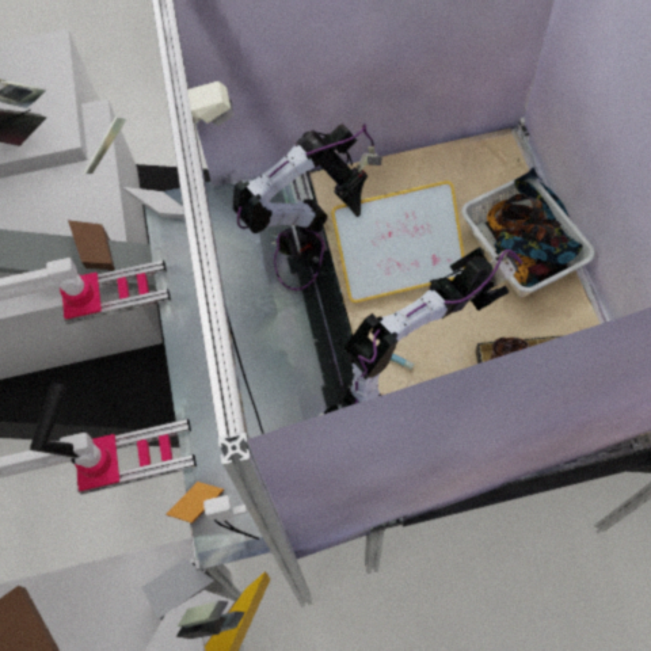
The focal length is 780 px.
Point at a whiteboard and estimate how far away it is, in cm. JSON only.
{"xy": [387, 229], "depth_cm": 223.2}
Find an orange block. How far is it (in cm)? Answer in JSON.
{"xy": [193, 507], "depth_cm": 203.9}
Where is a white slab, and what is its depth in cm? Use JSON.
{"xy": [164, 208], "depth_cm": 246.3}
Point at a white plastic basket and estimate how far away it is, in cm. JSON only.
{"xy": [555, 208], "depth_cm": 232.3}
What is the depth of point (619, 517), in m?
2.50
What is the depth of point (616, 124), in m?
1.98
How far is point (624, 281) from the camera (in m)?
2.14
